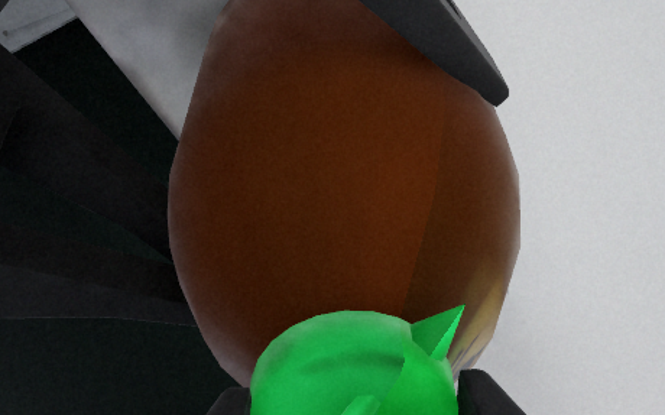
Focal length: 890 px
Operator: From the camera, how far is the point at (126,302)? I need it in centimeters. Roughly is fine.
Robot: roughly 15 centimeters
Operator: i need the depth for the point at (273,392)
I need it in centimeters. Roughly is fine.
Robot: roughly 11 centimeters
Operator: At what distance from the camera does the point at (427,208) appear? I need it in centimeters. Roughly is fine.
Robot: roughly 12 centimeters
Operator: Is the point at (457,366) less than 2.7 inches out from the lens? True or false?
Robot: false
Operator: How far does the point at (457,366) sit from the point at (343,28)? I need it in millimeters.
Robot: roughly 59 millimeters
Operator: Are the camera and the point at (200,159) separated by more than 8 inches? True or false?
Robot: false
